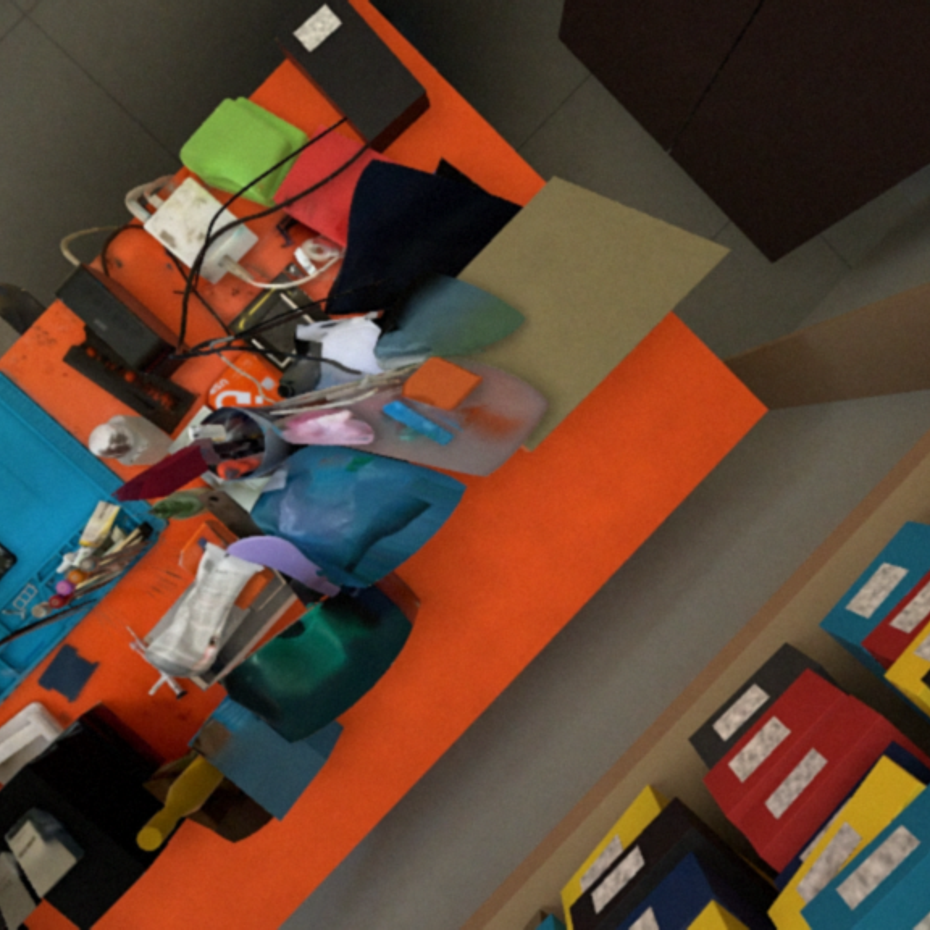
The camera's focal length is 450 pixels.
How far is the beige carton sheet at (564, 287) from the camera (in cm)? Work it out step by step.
Physical size ≈ 21.2 cm
Opposite edges: (503, 227), (629, 351)
Size in the image = √((629 - 503)² + (351 - 227)²) = 177 px
Distance = focal length × physical size / size in the image = 450 × 21.2 / 177 = 53.9 cm
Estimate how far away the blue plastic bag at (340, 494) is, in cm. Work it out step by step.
Physical size ≈ 19.0 cm
Opposite edges: (286, 460), (422, 546)
Size in the image = √((422 - 286)² + (546 - 460)²) = 161 px
Distance = focal length × physical size / size in the image = 450 × 19.0 / 161 = 53.1 cm
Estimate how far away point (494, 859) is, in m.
0.69
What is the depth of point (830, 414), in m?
0.89
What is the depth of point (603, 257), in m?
0.55
